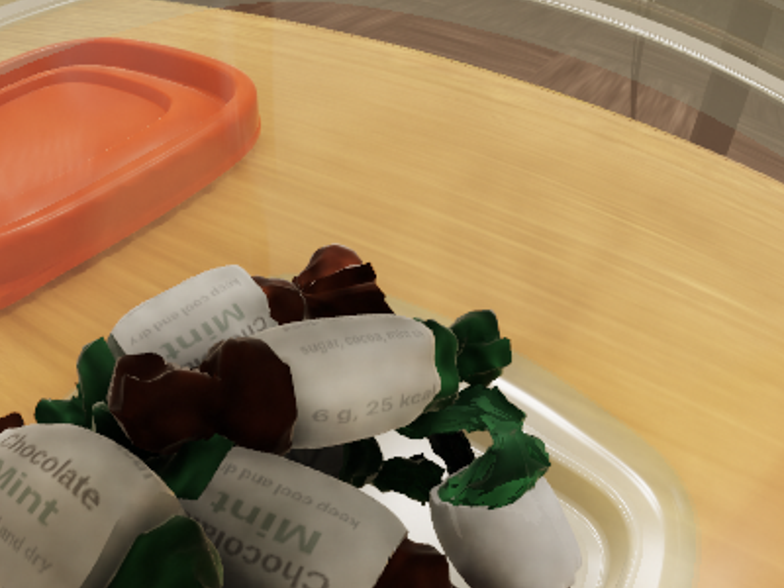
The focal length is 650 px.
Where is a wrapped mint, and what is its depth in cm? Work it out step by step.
Location: (324, 373)
Opposite edges: (299, 321), (323, 446)
Size in pixels = sqrt((323 - 299)^2 + (446 - 321)^2) = 127 px
Actual size ≈ 1.4 cm
Distance = focal length * actual size / size in pixels = 650 * 1.4 / 127 = 7.2 cm
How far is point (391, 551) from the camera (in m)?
0.060
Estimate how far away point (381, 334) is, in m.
0.072
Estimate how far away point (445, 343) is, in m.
0.080
